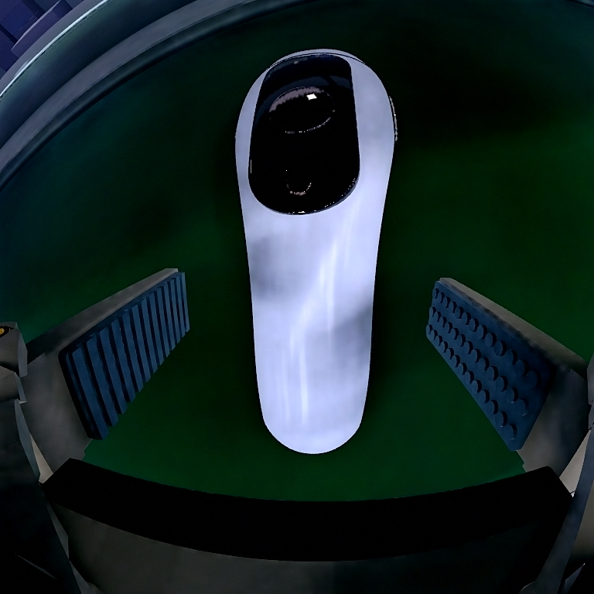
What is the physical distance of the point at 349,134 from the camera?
0.311 ft

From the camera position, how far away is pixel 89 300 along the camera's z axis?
17.8 cm

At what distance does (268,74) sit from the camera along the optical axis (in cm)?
11.4

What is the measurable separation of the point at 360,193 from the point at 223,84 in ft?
0.581

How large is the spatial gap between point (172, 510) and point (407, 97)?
0.703 feet

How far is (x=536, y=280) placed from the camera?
123mm

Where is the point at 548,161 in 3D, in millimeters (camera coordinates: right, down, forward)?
(155, -84, 130)

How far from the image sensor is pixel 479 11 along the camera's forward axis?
162 millimetres

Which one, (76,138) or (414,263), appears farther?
(76,138)

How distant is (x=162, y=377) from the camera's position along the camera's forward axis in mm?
155

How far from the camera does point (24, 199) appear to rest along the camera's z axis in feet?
0.774

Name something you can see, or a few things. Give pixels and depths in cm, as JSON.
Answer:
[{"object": "white handheld appliance", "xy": [289, 199], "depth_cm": 9.5}]

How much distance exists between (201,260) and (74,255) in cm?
12.2

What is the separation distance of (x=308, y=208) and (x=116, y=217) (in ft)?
0.538

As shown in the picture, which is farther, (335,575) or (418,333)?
(418,333)

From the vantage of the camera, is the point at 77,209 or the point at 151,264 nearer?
the point at 151,264

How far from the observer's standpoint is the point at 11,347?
0.027 metres

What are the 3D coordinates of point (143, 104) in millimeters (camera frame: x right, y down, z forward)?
(-137, -172, 211)
